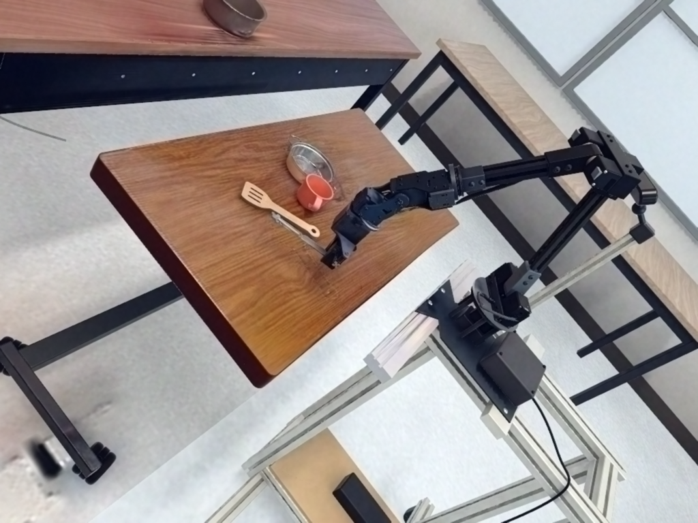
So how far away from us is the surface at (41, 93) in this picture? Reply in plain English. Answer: The surface at (41, 93) is at a depth of 815 mm.
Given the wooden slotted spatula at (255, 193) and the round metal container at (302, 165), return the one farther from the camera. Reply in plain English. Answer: Of the wooden slotted spatula at (255, 193) and the round metal container at (302, 165), the one with the larger depth is the round metal container.
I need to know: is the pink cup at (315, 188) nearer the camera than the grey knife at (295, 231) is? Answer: no
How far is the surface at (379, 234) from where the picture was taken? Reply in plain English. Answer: The z-distance from the camera to the surface at (379, 234) is 1049 mm.
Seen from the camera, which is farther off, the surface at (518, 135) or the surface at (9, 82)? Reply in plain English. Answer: Between the surface at (9, 82) and the surface at (518, 135), the one that lies farther from the camera is the surface at (518, 135).
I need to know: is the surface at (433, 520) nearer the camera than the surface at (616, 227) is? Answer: yes
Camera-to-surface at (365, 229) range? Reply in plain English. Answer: The picture puts the surface at (365, 229) at a depth of 752 mm.
